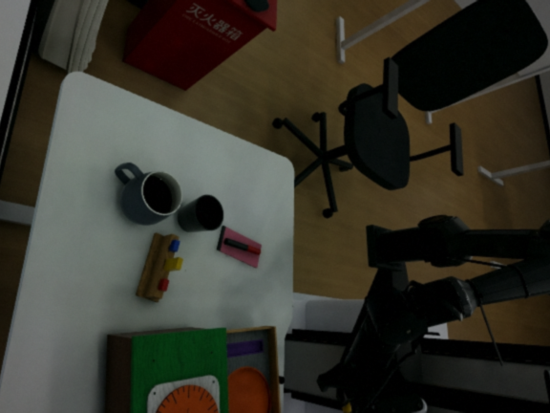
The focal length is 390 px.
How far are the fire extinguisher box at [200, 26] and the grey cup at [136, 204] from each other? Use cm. approximately 99.6 centimeters
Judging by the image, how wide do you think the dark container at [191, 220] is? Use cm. approximately 9.0 centimeters
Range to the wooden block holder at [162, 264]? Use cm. approximately 69.7 centimeters
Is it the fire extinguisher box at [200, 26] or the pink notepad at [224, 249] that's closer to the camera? the pink notepad
